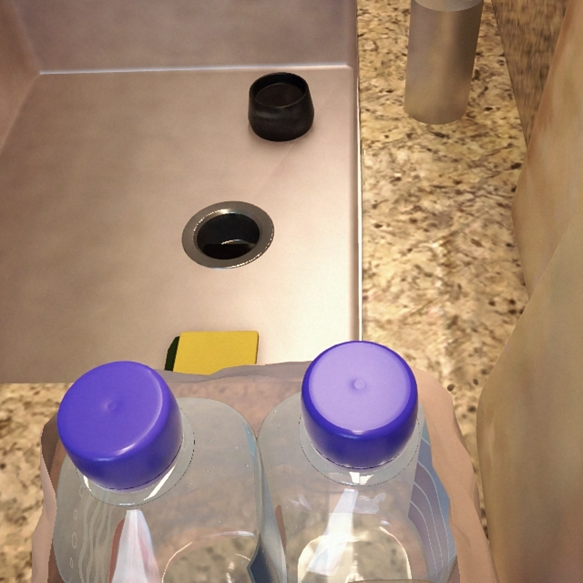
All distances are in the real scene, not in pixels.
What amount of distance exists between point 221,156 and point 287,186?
8.6cm

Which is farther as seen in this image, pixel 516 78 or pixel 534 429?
pixel 516 78

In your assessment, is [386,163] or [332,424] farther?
[386,163]

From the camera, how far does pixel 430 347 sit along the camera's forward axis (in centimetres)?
39.3

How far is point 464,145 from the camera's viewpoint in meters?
0.499

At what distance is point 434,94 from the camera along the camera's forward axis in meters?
0.495

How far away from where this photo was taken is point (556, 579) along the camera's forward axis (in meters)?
0.244

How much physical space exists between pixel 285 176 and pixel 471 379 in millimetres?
376

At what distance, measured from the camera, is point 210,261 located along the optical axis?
0.633 meters

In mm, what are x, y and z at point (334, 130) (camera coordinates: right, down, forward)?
(46, -172, 739)

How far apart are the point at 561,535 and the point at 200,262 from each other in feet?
1.456

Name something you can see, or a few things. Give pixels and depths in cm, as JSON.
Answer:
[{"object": "small black cylinder", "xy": [275, 107], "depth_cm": 70.3}]

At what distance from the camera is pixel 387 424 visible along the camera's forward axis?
16.6cm

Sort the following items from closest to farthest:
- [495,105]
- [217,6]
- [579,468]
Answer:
[579,468]
[495,105]
[217,6]

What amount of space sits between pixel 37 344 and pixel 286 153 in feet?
1.028

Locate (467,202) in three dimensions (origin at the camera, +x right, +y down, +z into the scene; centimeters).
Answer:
(11.8, -5.9, 46.2)

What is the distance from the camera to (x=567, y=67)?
1.118 feet

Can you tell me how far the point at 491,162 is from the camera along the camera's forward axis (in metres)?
0.485
